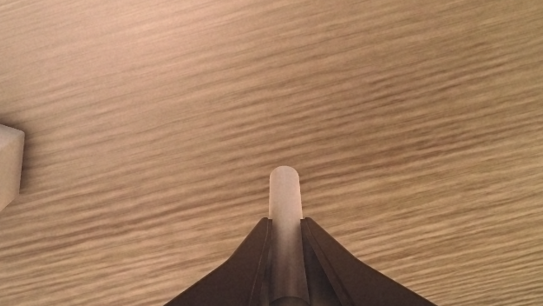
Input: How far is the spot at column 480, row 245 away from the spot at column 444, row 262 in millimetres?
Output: 17 mm
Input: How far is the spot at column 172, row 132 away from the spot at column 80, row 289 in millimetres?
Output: 89 mm
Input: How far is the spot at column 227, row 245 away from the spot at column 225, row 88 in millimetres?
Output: 68 mm
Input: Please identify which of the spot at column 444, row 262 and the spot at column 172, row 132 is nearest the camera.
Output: the spot at column 172, row 132
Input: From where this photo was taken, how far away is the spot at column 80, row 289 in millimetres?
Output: 182 mm
